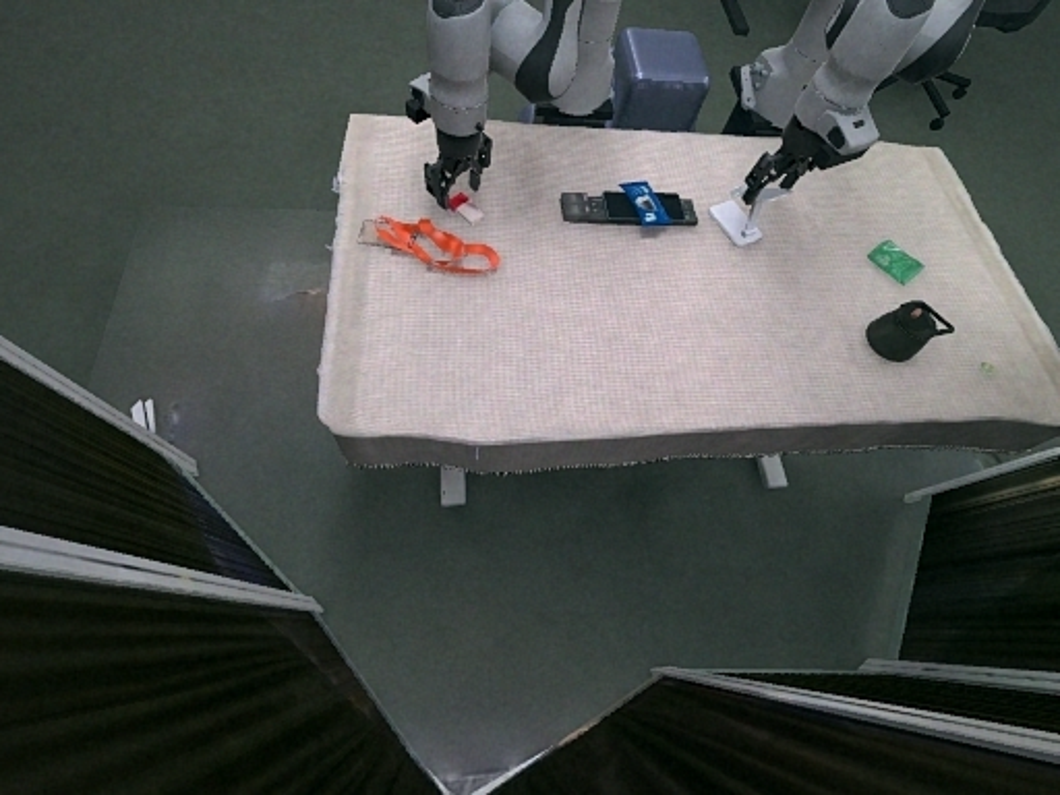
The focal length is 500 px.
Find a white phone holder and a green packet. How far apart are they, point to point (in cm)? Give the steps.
White phone holder: at (729, 218), depth ≈ 101.5 cm
Green packet: at (897, 261), depth ≈ 102.2 cm
Gap across the image ≈ 35.6 cm
Depth gap = 102.2 - 101.5 = 0.7 cm
Distance = √(gap across the image² + depth gap²) = √(35.6² + 0.7²) = 35.6 cm
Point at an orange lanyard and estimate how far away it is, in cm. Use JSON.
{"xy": [470, 249], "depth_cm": 90.9}
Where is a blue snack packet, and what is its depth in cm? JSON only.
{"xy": [634, 189], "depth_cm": 98.3}
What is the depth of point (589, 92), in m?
1.059
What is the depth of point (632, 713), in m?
1.102
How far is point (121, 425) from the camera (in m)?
1.088
